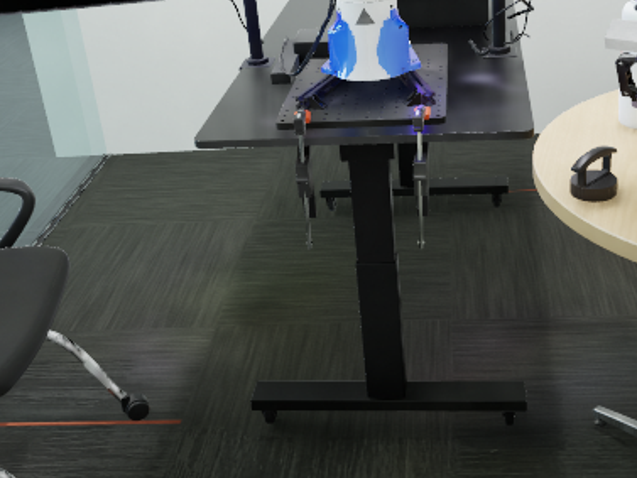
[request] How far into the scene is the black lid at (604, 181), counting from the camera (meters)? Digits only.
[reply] 1.37
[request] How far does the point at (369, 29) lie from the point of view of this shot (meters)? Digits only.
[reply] 1.70
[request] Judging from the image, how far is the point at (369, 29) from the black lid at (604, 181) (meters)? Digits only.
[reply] 0.55
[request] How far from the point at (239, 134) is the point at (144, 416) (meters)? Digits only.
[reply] 0.77
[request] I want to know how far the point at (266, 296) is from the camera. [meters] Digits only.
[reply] 2.58
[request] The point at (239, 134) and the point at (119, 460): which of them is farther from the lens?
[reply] point at (119, 460)
